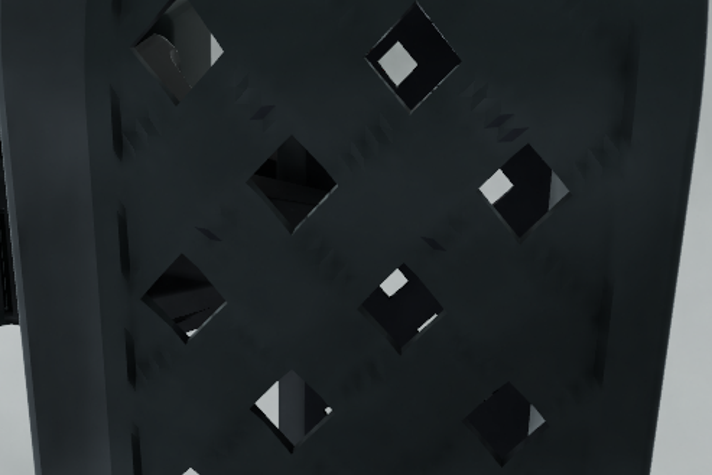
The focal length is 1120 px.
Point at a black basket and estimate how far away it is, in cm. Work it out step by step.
Position in the image: (533, 302)
Edge pixels: (8, 208), (678, 275)
Span in the image = sqrt((678 - 8)^2 + (275 - 208)^2) = 673 px
Actual span ≈ 6.1 cm
Distance from the camera = focal length * actual span / span in the image = 1120 * 6.1 / 673 = 10.2 cm
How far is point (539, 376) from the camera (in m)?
0.106
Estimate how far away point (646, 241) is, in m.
0.100
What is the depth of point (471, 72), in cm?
9.7
